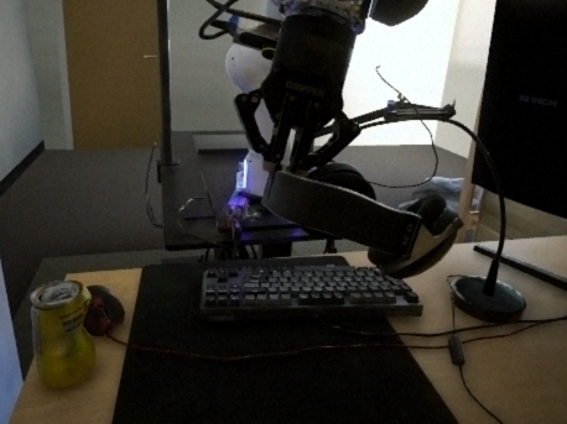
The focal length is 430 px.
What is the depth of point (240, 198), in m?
1.12
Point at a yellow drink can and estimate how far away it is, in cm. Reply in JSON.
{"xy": [55, 359], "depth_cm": 52.1}
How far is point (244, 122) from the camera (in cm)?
41.0
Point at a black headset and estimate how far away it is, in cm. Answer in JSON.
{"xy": [405, 242], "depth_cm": 37.1}
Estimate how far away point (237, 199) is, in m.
1.14
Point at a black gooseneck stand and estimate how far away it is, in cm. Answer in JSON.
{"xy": [483, 298], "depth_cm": 74.1}
